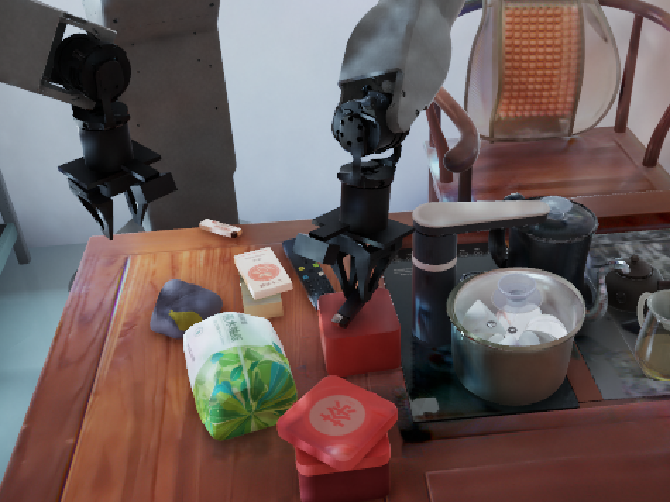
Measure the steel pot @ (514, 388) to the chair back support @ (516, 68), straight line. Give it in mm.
roughly 1260 millimetres
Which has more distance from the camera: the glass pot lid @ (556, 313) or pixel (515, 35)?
pixel (515, 35)
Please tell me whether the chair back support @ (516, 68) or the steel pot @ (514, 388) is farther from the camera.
the chair back support
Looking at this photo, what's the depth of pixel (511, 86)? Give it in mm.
roughly 1994 millimetres
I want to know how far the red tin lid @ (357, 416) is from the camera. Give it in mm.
roughly 793 millimetres
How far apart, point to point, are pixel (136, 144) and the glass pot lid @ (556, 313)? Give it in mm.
roughly 555 millimetres
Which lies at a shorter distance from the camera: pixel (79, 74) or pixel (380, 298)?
pixel (79, 74)
